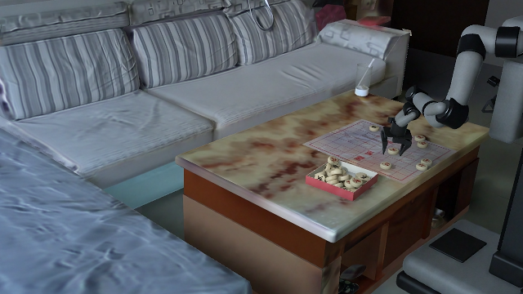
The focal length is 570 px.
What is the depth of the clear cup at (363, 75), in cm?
318.8
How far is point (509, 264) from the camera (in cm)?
204.6
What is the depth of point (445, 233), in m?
2.360
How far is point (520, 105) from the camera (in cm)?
186.8
